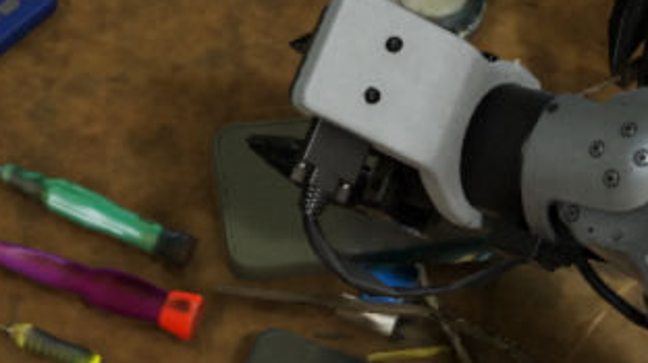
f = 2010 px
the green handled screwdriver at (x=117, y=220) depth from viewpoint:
35.6 in
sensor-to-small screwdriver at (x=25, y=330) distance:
34.5 in
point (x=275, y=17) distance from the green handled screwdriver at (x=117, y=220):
5.9 in
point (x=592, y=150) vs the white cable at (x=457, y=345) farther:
The white cable at (x=457, y=345)
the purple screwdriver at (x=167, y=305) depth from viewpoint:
34.6 in
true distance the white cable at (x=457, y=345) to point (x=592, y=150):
8.7 in
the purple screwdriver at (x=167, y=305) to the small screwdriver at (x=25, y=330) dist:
2.5 in
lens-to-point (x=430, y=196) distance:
28.9 in
